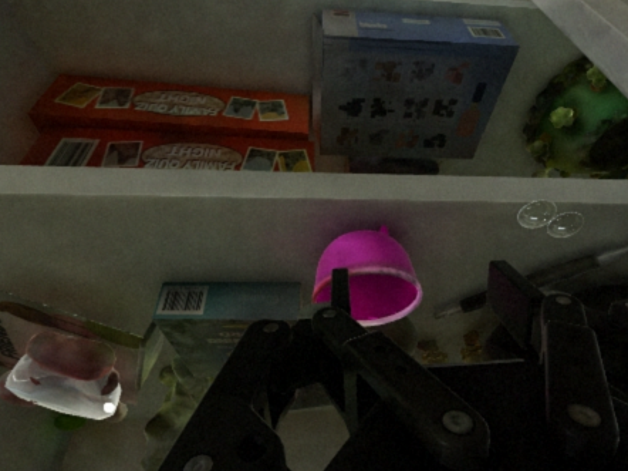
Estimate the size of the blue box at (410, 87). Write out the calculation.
Physical size ≈ 19.9 cm
Edges: (312, 81), (499, 93)
Size in the image = √((499 - 312)² + (93 - 81)²) = 187 px
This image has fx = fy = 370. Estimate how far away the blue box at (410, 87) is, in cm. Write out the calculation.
Distance = focal length · physical size / size in the image = 370 · 19.9 / 187 = 39.4 cm
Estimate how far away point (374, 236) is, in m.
0.192
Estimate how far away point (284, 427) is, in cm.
48.1
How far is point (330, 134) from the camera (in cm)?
42.2
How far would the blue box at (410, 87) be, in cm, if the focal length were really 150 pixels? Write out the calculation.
Distance = focal length · physical size / size in the image = 150 · 19.9 / 187 = 16.0 cm
